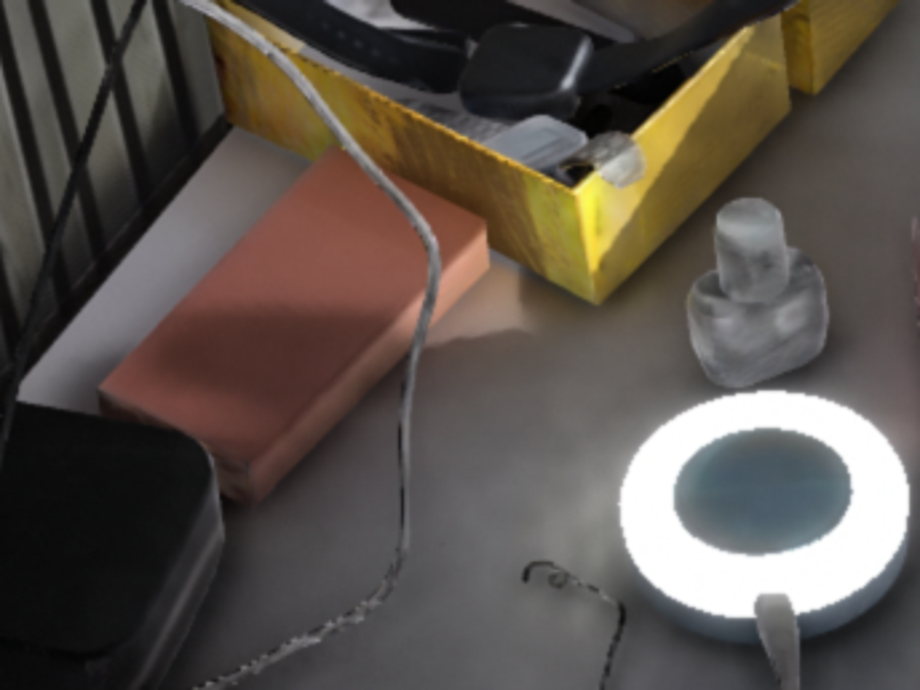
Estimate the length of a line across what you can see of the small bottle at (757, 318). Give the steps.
Actual size ≈ 4.2 cm
Endpoints: (692, 340), (825, 297)
Size in pixels = √((825 - 692)² + (340 - 297)²) = 140 px
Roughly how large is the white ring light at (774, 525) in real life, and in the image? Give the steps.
Actual size ≈ 8.3 cm
Endpoints: (660, 430), (871, 606)
Size in pixels = √((871 - 660)² + (606 - 430)²) = 275 px
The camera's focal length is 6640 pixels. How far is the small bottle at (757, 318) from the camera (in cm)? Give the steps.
Distance from the camera = focal length · actual size / size in pixels = 6640 · 4.2 / 140 = 199.2 cm
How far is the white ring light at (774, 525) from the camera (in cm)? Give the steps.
Distance from the camera = focal length · actual size / size in pixels = 6640 · 8.3 / 275 = 200.4 cm
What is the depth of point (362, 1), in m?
2.12
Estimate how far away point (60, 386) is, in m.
2.02
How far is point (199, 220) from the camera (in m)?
2.06
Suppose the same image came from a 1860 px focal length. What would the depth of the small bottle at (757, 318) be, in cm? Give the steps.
Distance from the camera = focal length · actual size / size in pixels = 1860 · 4.2 / 140 = 55.8 cm
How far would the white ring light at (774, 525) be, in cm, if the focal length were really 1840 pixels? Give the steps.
Distance from the camera = focal length · actual size / size in pixels = 1840 · 8.3 / 275 = 55.5 cm
